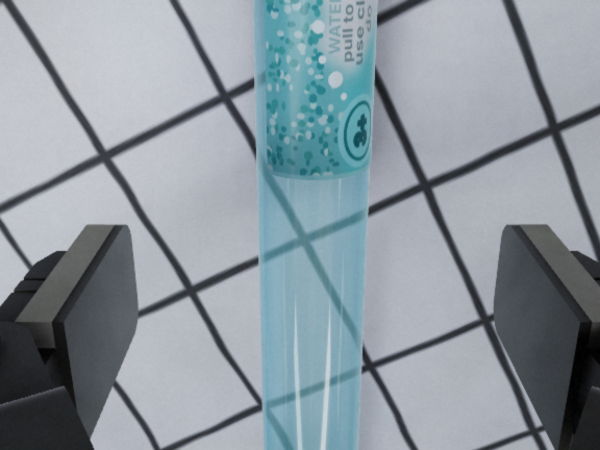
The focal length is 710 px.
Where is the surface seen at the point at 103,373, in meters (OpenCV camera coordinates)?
(-0.031, 0.023, 0.113)

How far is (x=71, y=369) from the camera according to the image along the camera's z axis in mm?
97

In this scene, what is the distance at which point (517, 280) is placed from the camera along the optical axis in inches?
4.75

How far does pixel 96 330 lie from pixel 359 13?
90mm

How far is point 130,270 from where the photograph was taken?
0.426 ft

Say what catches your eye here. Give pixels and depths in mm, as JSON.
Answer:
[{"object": "blue toy", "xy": [326, 151], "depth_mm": 164}]

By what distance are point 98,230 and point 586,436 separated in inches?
3.39

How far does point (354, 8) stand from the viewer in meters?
0.154

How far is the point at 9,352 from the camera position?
86mm

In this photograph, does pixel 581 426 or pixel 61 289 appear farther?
pixel 61 289

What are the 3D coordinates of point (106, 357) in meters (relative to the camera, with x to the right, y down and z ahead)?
(-0.031, 0.021, 0.114)

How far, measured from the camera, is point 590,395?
0.069 meters

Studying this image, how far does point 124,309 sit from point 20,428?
0.061 meters

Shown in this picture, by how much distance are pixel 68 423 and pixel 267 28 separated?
0.366 ft

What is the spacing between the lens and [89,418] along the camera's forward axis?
0.105m

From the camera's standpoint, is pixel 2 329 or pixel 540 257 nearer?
pixel 2 329

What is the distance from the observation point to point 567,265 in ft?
0.360

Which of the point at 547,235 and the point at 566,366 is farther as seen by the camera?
the point at 547,235
